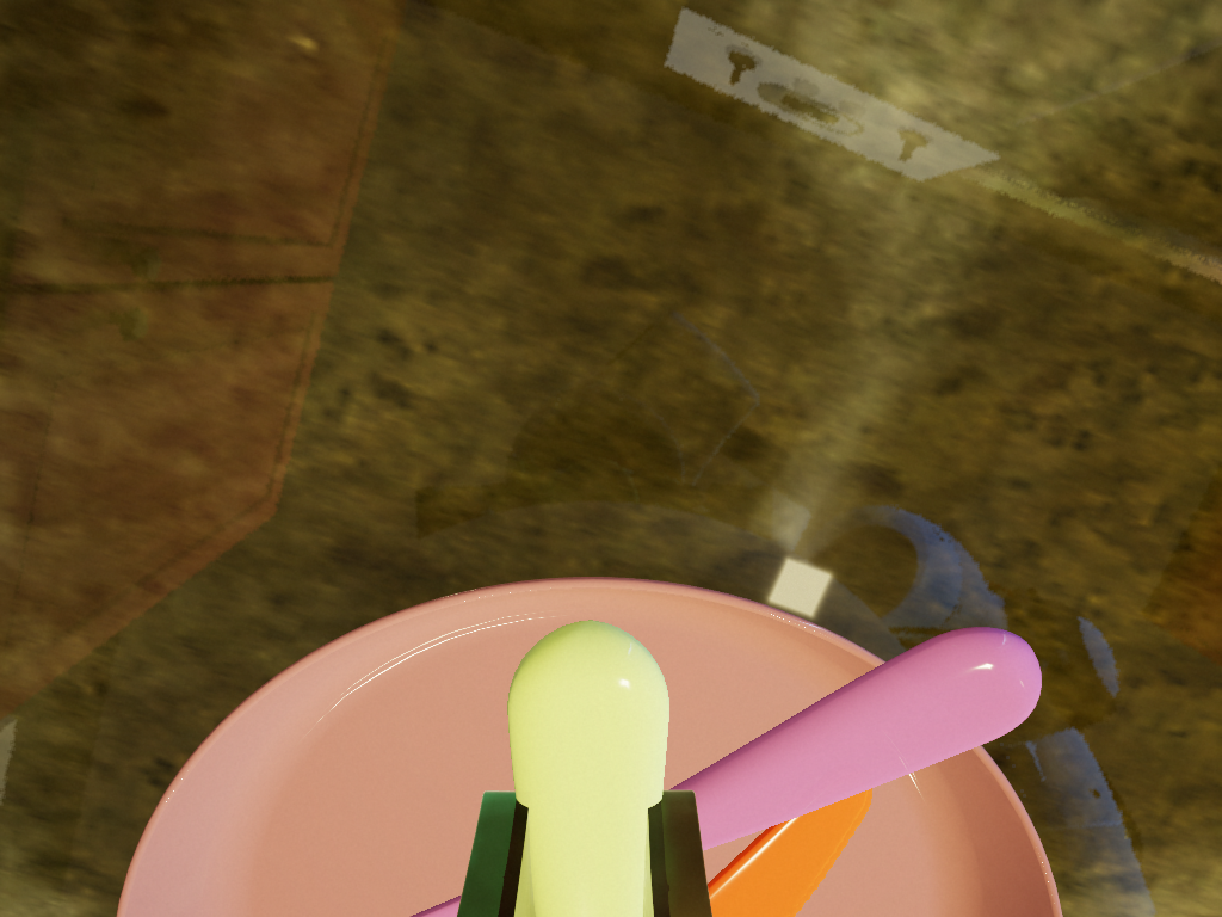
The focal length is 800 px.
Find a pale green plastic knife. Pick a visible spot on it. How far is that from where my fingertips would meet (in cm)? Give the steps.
Where the fingertips would meet: at (589, 844), depth ≈ 12.3 cm
Pale green plastic knife: at (590, 715), depth ≈ 10.9 cm
Forward = object depth - fingertip depth = 10.9 - 12.3 = -1.4 cm
Right of the fingertips ≈ 0.0 cm
Down from the fingertips ≈ -2.4 cm
Total distance = sqrt(forward^2 + right^2 + down^2) = sqrt((-1.4)^2 + 0.0^2 + (-2.4)^2) = 2.8 cm
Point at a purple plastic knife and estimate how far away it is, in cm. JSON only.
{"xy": [907, 714], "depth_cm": 13.6}
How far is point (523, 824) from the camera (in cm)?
11.2
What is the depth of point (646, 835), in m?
0.116
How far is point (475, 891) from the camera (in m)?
0.101
